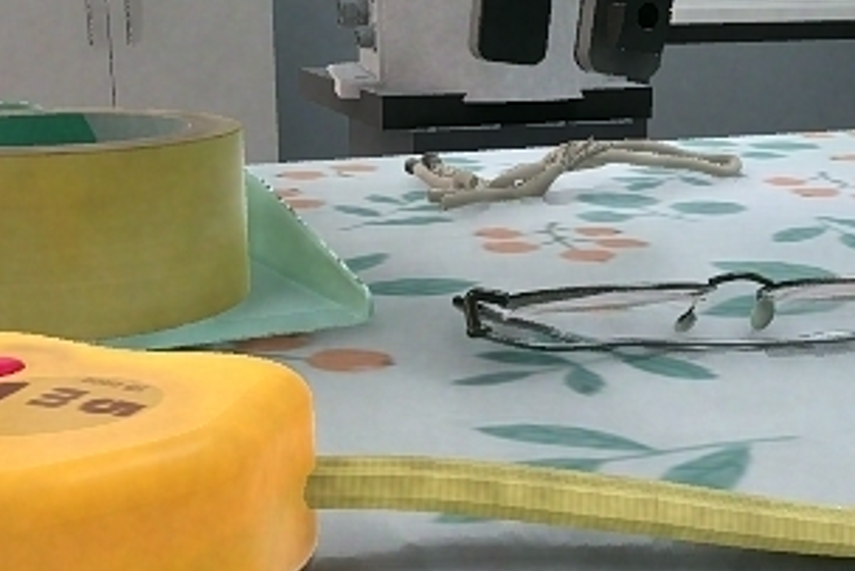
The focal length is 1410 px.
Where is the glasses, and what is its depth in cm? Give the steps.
Location: (631, 305)
Endpoints: (724, 273), (724, 351)
Span in pixels = 351 - 273 = 78 px
Actual span ≈ 1.9 cm
Depth = focal length × actual span / span in pixels = 1410 × 1.9 / 78 = 34.3 cm
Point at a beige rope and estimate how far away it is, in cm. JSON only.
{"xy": [445, 184], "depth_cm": 58.2}
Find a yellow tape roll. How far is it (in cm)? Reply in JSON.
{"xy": [49, 184], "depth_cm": 33.9}
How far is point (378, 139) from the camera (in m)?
0.865
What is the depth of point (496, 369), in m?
0.341
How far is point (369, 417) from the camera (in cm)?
30.4
